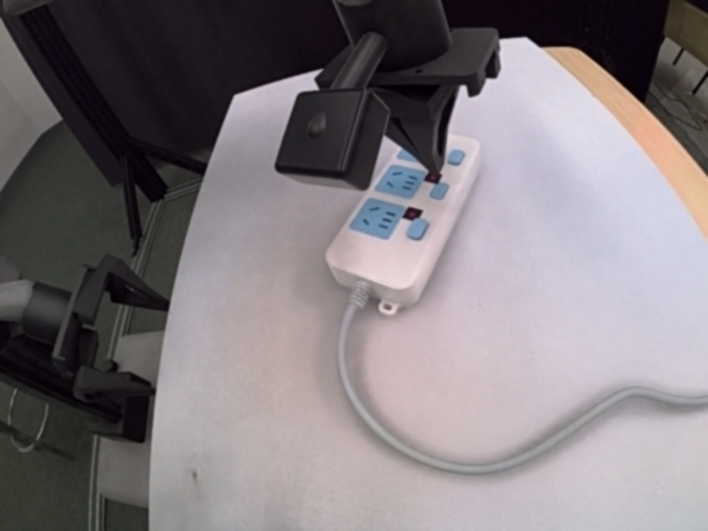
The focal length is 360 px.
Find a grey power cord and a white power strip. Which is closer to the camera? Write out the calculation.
Grey power cord: pixel (555, 440), depth: about 16.7 cm
White power strip: pixel (405, 205), depth: about 27.0 cm
Compare the depths: 16.7 < 27.0
Closer to the camera: grey power cord
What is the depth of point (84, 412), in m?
0.557
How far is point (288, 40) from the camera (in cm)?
121.1
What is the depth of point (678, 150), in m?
0.298
